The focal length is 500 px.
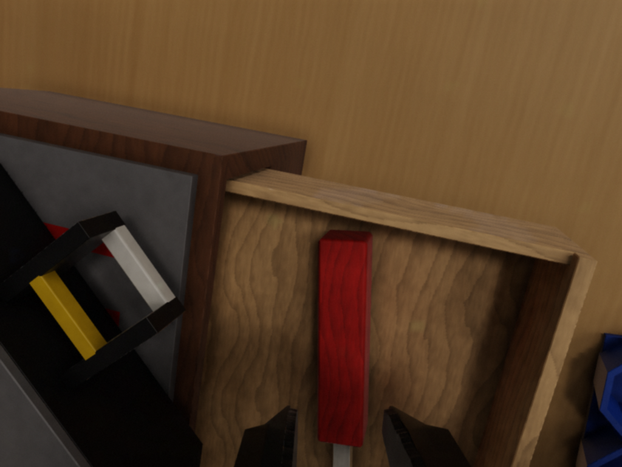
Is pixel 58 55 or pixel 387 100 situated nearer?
pixel 387 100

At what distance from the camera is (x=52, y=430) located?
126mm

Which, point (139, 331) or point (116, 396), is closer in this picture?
point (139, 331)

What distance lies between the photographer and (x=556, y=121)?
0.228 m

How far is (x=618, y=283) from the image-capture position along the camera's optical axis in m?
0.237

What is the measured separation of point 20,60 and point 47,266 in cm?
20.7

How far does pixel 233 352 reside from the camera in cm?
21.7

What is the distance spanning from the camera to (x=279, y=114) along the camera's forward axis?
0.255 m

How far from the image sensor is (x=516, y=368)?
0.574ft

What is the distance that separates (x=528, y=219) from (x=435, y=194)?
0.045 metres

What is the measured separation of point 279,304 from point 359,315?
0.041 meters

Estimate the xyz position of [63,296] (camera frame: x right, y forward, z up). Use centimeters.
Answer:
(-6.5, 13.2, -1.7)

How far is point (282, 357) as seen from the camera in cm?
21.2

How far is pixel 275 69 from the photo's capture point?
0.250 metres

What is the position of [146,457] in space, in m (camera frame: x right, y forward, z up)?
(-0.048, 0.145, -0.065)

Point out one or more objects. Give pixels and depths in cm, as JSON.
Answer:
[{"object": "pan", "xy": [91, 360], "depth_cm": 13.2}]

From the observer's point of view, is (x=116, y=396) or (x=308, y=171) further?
(x=308, y=171)

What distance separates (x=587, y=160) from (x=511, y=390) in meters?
0.118
